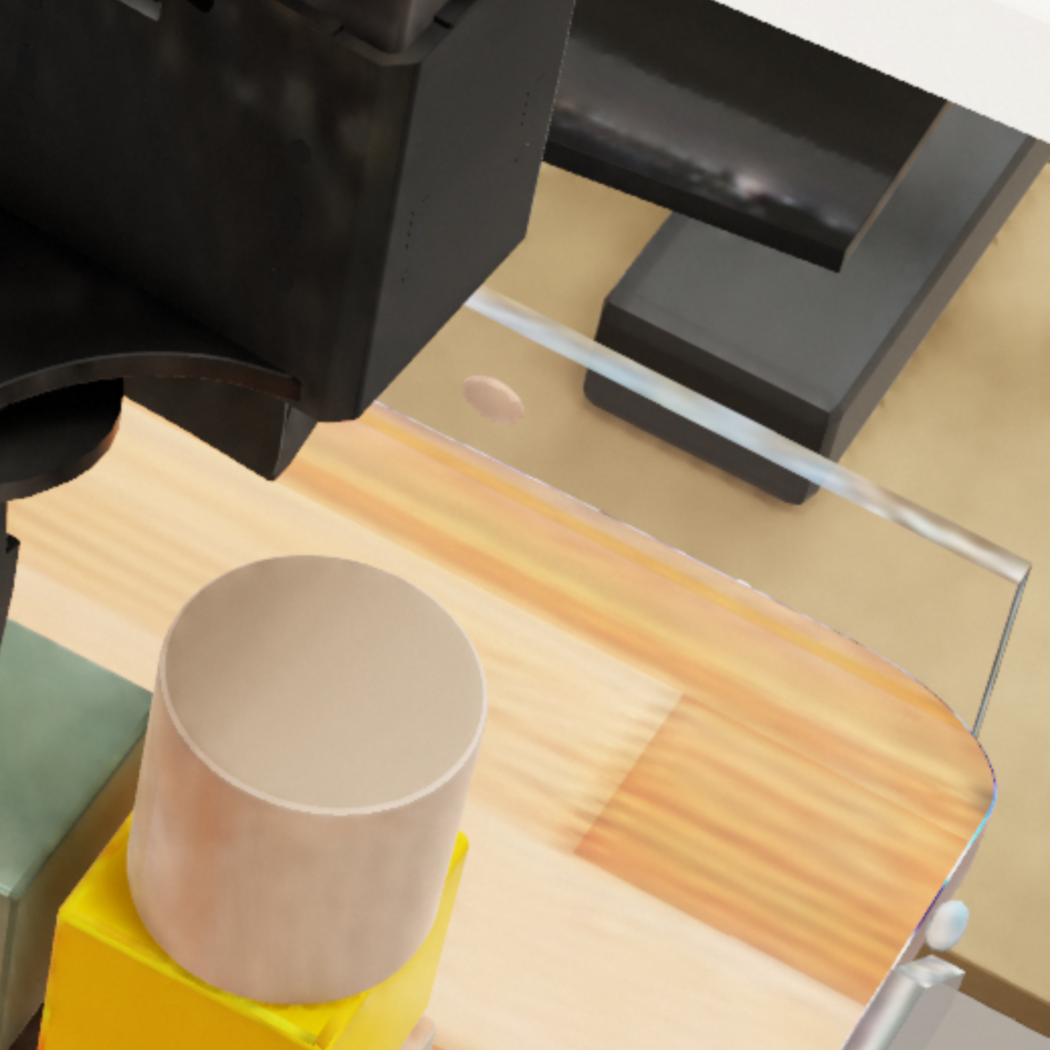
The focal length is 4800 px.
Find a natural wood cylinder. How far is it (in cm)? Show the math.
Position in the image: (346, 703)
Endpoints: (269, 1003), (344, 559)
Size in the image = √((344 - 269)² + (1003 - 559)²) = 450 px
Real size ≈ 4.1 cm
Depth = focal length · real size / size in the image = 4800 · 4.1 / 450 = 43.7 cm
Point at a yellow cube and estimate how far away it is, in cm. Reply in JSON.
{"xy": [106, 1006], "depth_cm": 44.5}
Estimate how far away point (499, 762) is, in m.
0.566
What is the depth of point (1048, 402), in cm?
111.7
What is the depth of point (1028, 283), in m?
1.140
